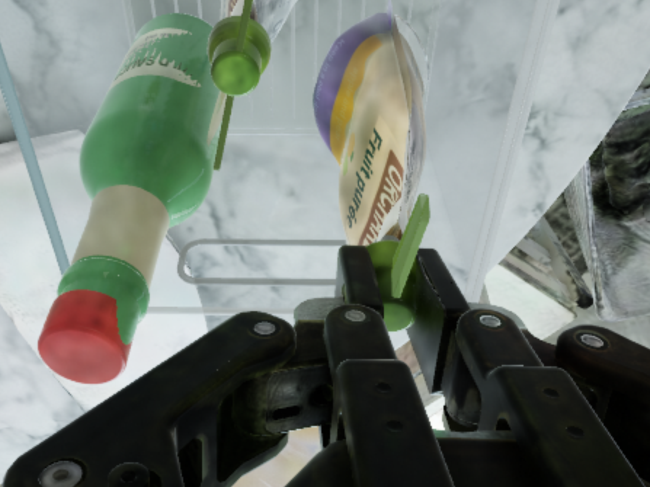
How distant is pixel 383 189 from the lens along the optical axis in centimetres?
18.5

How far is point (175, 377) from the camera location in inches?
4.05

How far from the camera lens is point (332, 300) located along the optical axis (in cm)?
14.4

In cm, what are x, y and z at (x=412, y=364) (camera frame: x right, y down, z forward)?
(12.6, 17.6, 94.0)

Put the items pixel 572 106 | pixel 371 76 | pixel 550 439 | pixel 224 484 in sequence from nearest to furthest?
pixel 550 439
pixel 224 484
pixel 371 76
pixel 572 106

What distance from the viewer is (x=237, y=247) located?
38.4 centimetres

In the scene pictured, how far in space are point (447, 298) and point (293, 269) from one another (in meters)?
0.26

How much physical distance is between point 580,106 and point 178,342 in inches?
10.94

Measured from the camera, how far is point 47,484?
7.9cm

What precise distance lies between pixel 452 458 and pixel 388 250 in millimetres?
73

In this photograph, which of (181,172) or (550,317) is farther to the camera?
(550,317)

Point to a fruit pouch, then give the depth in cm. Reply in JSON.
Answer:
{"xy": [368, 96], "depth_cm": 19.5}

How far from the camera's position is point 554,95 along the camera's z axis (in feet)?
1.06

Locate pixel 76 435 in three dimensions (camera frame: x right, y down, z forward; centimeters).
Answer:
(-3.5, 2.7, 8.8)

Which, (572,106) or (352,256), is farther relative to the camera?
(572,106)

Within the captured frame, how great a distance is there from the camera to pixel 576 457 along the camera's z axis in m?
0.09

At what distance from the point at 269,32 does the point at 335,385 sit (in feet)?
0.48

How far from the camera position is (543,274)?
3.628 feet
